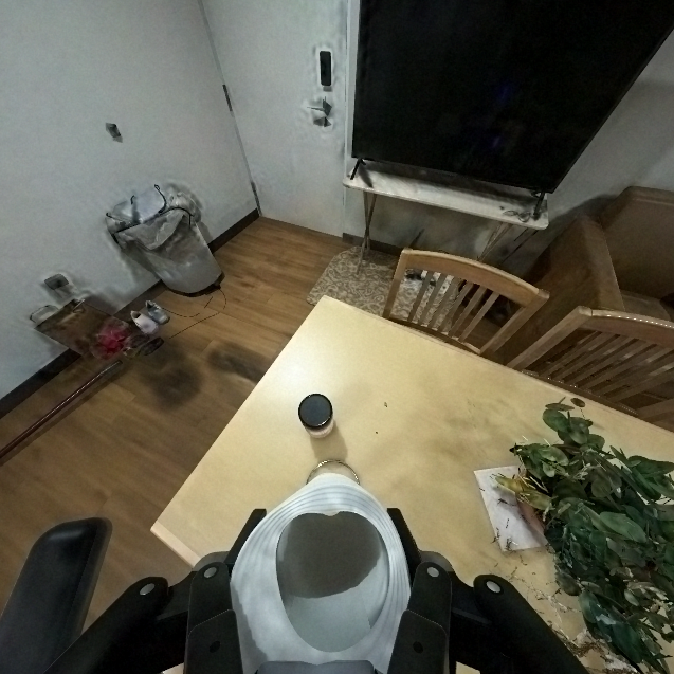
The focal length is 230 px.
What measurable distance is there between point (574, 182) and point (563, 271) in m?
0.508

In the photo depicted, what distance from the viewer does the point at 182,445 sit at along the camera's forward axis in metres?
1.236

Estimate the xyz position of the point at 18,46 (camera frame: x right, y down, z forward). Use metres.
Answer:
(-1.302, -1.189, 0.920)

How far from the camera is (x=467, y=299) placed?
64.47 inches

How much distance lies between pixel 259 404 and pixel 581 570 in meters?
0.656

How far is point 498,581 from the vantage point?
0.081 m

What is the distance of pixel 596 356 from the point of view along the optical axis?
2.488 feet

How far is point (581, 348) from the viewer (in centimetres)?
75.5

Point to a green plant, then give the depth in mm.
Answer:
[632, 567], 305 mm

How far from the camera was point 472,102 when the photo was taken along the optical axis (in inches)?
39.73

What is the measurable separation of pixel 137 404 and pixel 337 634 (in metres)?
1.766

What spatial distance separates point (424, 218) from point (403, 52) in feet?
2.910

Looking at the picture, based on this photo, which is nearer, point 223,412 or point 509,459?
point 509,459

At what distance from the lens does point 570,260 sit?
118.3 cm

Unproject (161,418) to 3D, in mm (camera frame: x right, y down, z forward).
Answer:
(-1015, 466, 1313)

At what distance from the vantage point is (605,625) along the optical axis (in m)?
0.270

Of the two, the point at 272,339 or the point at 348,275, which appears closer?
the point at 272,339

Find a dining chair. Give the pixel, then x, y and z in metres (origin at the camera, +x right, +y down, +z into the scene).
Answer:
(477, 275), at (0.474, -0.209, 0.774)

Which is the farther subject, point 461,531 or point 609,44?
point 609,44
